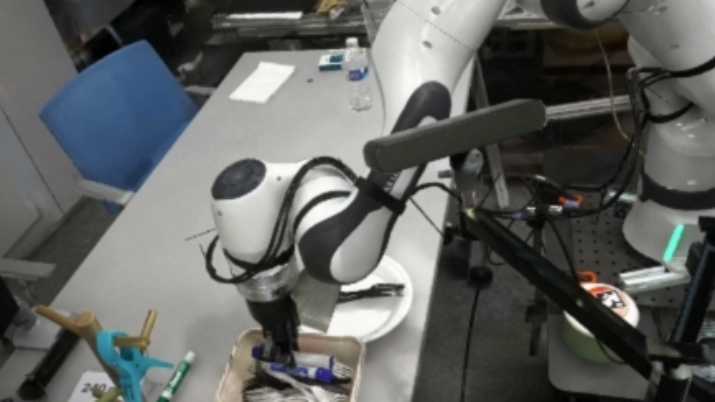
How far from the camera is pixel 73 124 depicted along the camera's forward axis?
5.528 feet

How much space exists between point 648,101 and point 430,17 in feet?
1.500

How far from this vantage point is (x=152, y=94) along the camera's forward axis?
1887 millimetres

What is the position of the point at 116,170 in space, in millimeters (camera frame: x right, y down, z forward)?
(-735, -92, 1800)

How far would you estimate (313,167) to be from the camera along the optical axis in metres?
0.757

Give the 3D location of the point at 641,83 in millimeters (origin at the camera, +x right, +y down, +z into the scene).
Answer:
(406, -170, 894)

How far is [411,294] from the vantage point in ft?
3.563

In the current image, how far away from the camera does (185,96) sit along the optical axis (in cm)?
195.6

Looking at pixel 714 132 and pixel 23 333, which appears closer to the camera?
pixel 714 132

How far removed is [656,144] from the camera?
3.141 ft

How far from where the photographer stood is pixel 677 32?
30.22 inches

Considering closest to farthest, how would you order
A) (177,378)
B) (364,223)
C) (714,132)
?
(364,223) < (714,132) < (177,378)

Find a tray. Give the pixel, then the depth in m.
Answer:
[340,350], 1.016 m

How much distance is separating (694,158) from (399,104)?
0.523 metres

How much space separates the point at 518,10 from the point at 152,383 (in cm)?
149.5

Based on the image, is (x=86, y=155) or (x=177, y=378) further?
(x=86, y=155)

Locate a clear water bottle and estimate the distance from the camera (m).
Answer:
[361,74], 1.544 m

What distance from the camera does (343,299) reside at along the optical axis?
111.2 cm

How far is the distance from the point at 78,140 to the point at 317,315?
48.66 inches
